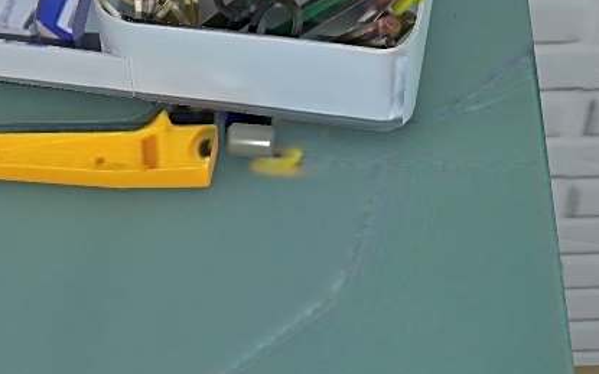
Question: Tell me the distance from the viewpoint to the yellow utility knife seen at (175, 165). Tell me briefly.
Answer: About 44.3 inches.

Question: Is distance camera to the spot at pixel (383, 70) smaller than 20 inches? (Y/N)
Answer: N

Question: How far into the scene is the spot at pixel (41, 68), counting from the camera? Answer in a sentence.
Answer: I'd say 44.8 inches.

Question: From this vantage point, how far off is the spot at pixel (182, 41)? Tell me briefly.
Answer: Estimated at 43.0 inches.

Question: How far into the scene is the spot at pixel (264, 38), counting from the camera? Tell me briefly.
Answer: Approximately 42.5 inches.

